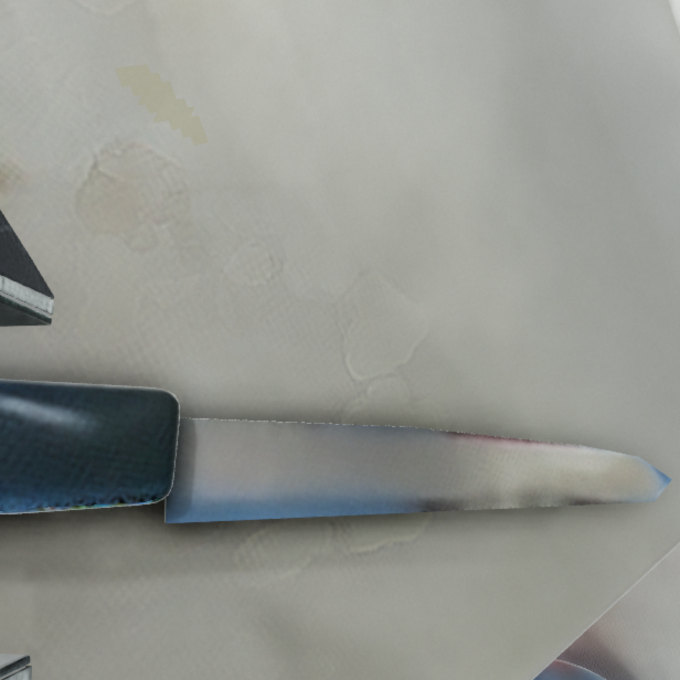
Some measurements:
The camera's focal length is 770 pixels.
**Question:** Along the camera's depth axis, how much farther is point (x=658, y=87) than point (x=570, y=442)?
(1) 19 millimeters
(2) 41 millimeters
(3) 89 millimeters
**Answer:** 3

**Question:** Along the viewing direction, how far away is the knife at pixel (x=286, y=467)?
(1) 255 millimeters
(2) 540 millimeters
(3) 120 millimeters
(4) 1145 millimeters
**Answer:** 1

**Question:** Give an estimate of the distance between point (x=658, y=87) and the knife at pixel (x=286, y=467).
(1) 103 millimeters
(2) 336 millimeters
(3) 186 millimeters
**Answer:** 2

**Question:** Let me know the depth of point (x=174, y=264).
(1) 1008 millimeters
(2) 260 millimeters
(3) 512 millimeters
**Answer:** 2

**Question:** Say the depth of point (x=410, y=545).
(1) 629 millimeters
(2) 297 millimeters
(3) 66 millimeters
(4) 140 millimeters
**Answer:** 2

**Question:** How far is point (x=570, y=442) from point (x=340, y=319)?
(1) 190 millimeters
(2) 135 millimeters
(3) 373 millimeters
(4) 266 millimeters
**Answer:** 2

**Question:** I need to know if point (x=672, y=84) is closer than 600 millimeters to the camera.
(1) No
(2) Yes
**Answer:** 2

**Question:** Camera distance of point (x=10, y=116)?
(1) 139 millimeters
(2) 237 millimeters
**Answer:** 2

